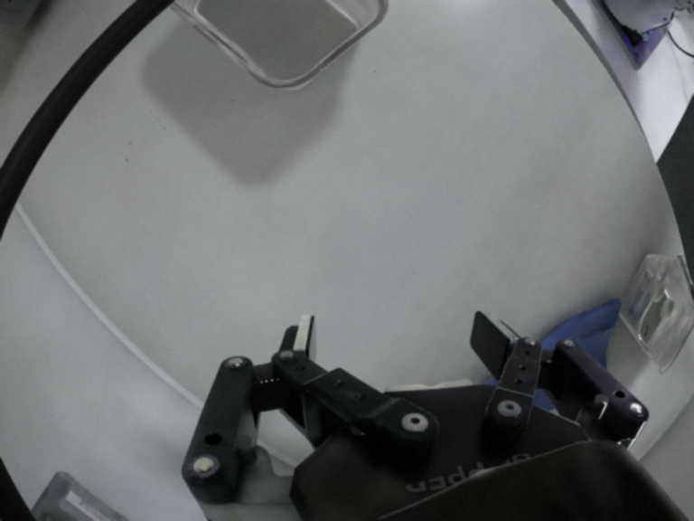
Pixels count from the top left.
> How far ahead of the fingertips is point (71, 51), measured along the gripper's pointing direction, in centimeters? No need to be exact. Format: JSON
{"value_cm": 9}
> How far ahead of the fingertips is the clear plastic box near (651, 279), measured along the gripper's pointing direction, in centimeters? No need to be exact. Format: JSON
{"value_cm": 5}
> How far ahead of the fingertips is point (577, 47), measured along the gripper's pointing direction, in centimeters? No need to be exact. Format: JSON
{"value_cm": 8}
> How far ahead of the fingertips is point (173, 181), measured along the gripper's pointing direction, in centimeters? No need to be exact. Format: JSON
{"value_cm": 9}
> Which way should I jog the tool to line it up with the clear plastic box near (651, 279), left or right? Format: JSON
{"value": "right"}
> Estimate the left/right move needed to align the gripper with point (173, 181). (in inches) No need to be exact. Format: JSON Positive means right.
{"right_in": -7}
